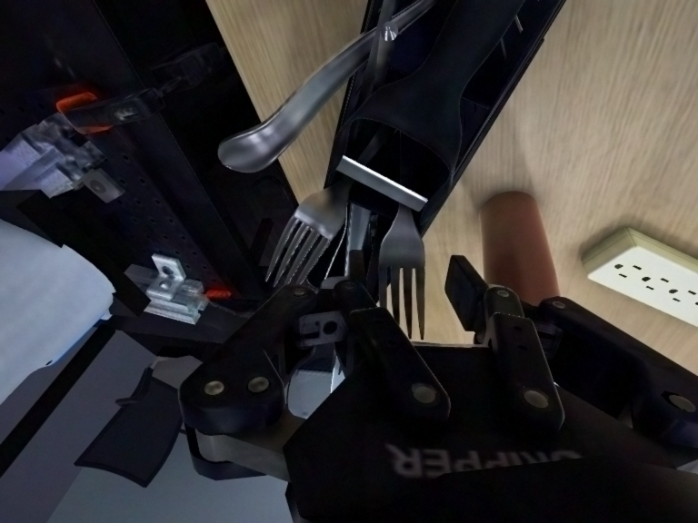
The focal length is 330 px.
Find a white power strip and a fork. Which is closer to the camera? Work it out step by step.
White power strip: at (607, 266), depth ≈ 28.4 cm
Fork: at (398, 242), depth ≈ 18.1 cm
Compare the depths: 18.1 < 28.4
Closer: fork
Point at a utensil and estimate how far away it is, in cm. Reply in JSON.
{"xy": [308, 94], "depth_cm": 12.4}
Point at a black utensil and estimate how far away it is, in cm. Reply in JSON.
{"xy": [423, 109], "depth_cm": 12.7}
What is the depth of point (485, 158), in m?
0.264
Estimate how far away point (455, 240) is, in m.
0.332
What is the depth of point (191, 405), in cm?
7.3
